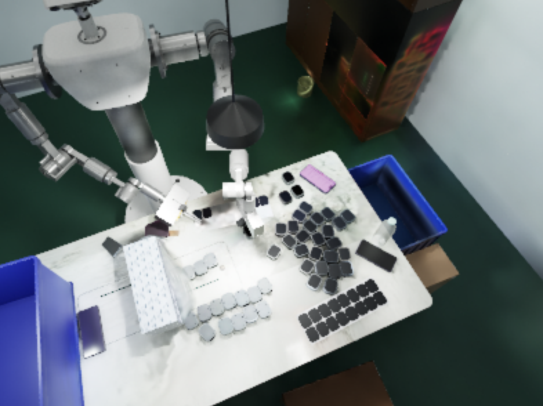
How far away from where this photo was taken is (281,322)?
1.456 metres

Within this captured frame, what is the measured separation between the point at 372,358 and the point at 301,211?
1.003 meters

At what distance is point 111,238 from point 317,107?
1978mm

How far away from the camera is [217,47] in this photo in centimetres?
119.1

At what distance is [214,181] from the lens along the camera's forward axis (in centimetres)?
260.9

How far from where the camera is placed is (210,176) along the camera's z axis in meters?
2.630

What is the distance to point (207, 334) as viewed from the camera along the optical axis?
1400 millimetres

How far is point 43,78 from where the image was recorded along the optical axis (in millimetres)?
1102

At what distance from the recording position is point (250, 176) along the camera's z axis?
8.672ft

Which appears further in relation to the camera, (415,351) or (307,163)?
(415,351)

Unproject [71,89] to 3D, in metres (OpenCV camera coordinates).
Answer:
(-0.651, -0.371, 1.149)

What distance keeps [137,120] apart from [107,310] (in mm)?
751

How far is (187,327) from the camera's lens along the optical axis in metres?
1.407

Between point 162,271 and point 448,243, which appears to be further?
point 448,243

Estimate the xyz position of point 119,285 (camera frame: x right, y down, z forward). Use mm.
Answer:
(-620, 332, 1491)

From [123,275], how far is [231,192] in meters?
0.622

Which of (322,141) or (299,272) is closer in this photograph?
(299,272)
